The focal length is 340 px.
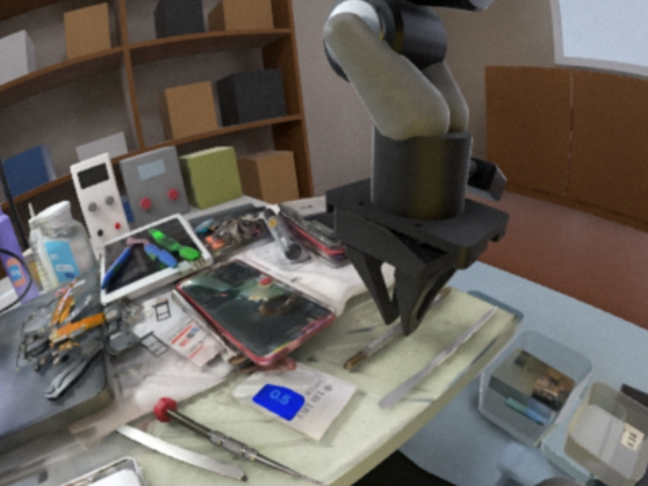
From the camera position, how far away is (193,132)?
3.815ft

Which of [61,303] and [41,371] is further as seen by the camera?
[61,303]

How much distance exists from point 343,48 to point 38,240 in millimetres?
447

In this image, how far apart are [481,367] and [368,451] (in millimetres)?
121

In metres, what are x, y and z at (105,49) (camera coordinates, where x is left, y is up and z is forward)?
(0.746, 0.681, 0.849)

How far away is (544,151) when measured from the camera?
1.391 m

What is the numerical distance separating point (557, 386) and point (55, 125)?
1.693m

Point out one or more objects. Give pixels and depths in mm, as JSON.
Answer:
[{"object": "red capped screwdriver", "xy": [167, 413], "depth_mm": 188}, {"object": "red framed phone", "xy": [271, 334], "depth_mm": 241}, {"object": "translucent plastic container", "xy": [601, 429], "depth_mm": 341}, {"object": "white flat battery", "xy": [329, 402], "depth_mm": 199}]

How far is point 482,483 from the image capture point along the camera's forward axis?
361mm

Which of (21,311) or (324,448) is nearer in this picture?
(324,448)

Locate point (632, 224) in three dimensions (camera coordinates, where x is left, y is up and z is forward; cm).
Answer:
(-144.3, 13.0, 110.2)

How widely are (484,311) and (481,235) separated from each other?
0.144 metres

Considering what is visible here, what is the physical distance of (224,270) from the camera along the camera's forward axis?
347 mm

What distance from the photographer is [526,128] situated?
142.9cm

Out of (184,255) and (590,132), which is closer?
(184,255)

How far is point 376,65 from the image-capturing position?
0.473 feet

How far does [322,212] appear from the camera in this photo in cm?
39.8

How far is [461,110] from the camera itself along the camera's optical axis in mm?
162
